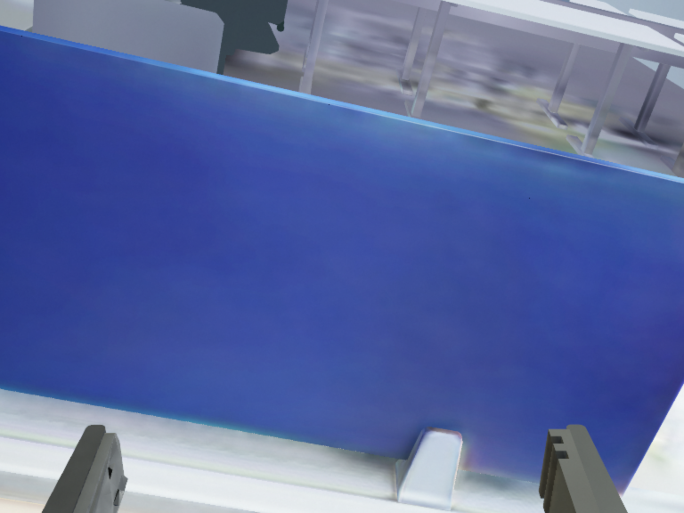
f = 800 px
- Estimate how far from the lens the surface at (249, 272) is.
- Roughly 60.3 cm.
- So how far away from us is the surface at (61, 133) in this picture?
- It's 55.0 cm away.
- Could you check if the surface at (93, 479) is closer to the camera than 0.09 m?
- no
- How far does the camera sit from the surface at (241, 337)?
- About 63.2 cm.
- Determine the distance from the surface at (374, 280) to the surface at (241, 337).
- The distance is about 11.7 cm.
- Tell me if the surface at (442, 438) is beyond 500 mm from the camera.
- yes
